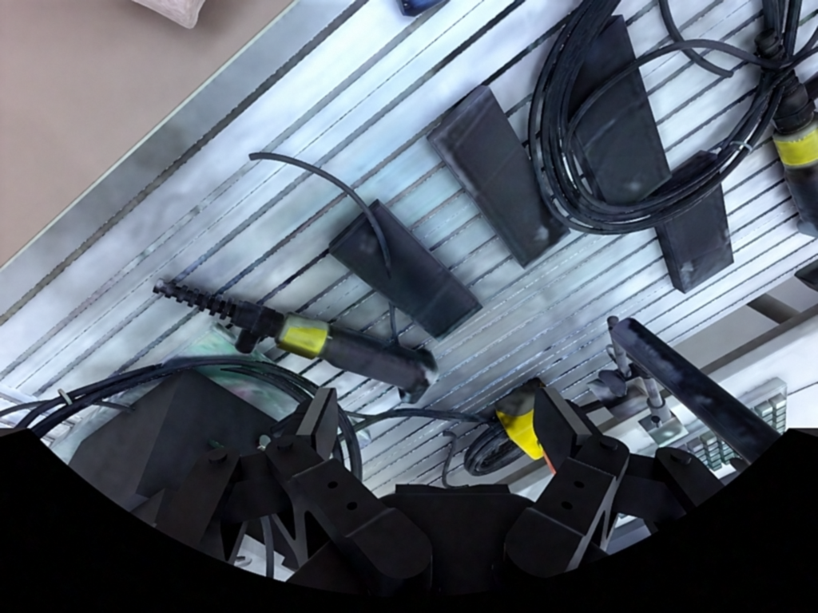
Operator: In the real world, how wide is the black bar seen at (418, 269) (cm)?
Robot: 6.0cm
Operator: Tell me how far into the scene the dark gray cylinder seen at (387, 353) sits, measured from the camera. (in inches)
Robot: 14.7in
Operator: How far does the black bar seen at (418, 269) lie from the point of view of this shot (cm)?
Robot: 34.2cm
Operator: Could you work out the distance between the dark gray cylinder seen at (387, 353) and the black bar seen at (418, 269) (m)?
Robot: 0.091m
